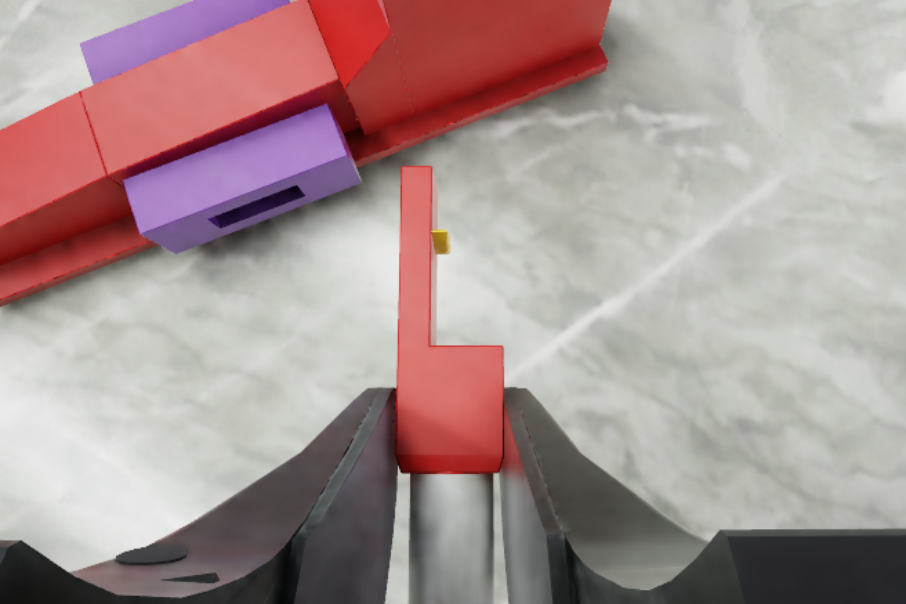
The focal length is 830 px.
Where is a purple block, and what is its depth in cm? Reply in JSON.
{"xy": [203, 209], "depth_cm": 20.2}
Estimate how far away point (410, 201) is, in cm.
14.5
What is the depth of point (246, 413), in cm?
22.3
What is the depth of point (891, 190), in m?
0.233
